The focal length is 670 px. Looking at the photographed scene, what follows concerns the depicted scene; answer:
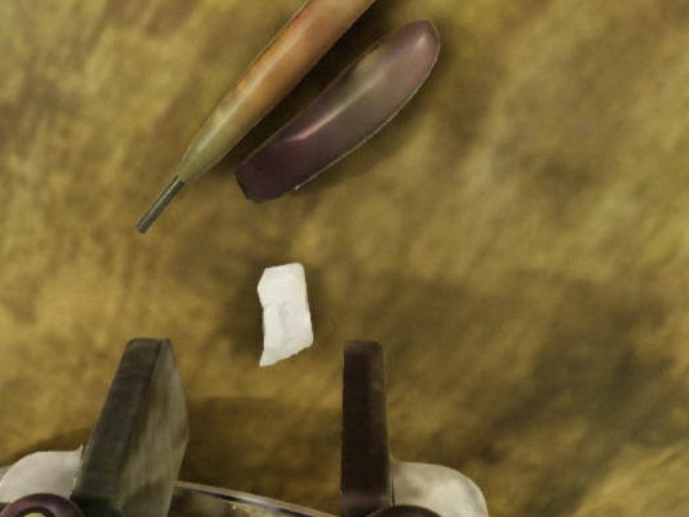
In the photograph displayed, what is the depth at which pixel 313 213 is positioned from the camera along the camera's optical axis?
0.143 meters

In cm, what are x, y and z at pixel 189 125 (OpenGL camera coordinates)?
(-3.2, 2.7, -13.5)

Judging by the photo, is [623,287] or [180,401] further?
[623,287]

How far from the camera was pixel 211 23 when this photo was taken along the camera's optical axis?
12.5cm

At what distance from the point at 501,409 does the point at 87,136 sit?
0.393ft

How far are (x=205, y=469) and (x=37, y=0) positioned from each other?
12.8cm

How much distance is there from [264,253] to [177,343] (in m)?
0.033

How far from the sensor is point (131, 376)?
0.098 meters

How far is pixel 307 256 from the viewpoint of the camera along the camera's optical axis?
0.485 feet

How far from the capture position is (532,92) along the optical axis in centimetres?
13.0

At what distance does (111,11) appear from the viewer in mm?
124

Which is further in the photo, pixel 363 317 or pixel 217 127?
pixel 363 317

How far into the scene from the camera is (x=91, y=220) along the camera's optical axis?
0.474 ft

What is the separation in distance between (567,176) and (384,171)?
0.039 m

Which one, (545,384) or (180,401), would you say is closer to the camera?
(180,401)

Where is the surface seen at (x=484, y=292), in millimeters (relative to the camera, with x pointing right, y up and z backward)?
(32, -8, -151)

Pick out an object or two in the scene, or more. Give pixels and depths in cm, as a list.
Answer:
- curved purple rod (375, 84): 11.5 cm
- small white block (277, 287): 14.3 cm

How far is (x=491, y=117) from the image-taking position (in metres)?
0.133
